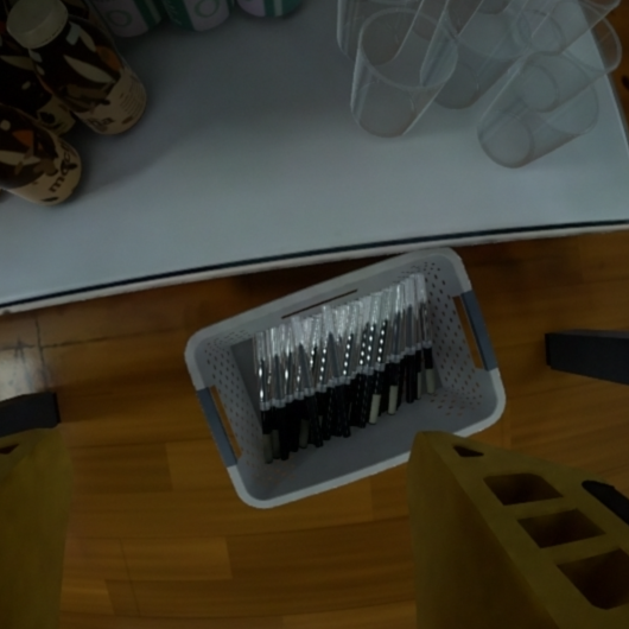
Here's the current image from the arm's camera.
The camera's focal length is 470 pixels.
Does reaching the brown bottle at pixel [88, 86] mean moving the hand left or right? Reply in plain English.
In the photo, the brown bottle at pixel [88, 86] is found to the left of the gripper.

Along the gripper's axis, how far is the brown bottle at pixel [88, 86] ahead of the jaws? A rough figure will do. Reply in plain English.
Along where the gripper points, the separation between its tips and the brown bottle at pixel [88, 86] is 0.26 m.

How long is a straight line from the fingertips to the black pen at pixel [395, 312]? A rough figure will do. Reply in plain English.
The black pen at pixel [395, 312] sits 0.39 m from the gripper's fingertips.

